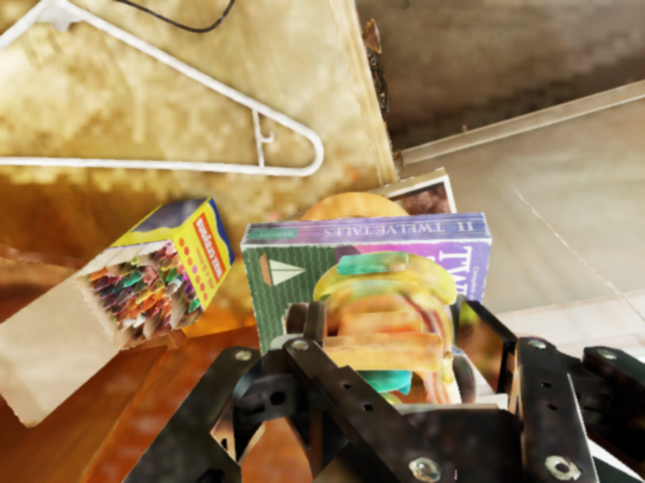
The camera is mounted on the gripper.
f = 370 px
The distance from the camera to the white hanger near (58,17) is 28.4 centimetres.
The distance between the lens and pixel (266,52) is 28.4 centimetres.
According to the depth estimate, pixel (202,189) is 34.8 centimetres from the camera.
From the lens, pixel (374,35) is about 35.5 centimetres away.
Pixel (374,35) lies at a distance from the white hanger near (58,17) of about 26.6 centimetres.
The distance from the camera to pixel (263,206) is 34.9 centimetres.
